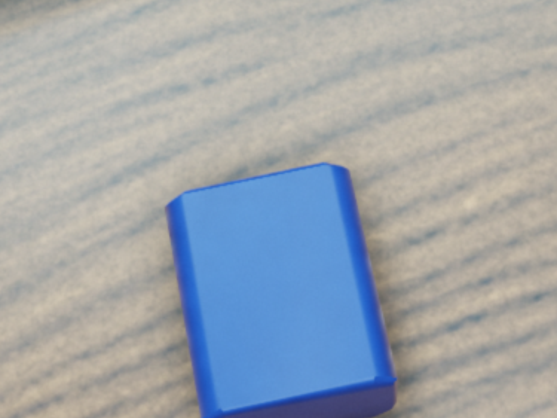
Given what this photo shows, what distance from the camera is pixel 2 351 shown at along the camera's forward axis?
206 millimetres

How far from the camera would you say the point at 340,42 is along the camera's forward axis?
22.1 centimetres

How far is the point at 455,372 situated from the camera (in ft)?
0.657

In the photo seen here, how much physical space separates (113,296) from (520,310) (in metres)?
0.059

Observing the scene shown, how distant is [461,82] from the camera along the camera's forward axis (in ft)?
0.711

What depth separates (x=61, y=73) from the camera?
0.729 feet

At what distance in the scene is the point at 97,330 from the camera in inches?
8.12

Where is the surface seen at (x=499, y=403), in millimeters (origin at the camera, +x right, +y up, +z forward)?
(31, -27, 198)

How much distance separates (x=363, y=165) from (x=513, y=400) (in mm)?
42

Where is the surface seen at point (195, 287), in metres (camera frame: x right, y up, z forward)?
(-0.011, -0.010, 0.188)

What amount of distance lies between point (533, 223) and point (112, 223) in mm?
63

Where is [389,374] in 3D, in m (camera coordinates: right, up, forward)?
(0.014, -0.021, 0.183)

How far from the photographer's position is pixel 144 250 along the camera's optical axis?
0.690 feet

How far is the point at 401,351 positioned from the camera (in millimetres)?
202

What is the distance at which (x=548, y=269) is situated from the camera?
205 millimetres

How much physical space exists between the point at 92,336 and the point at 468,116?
0.065 metres
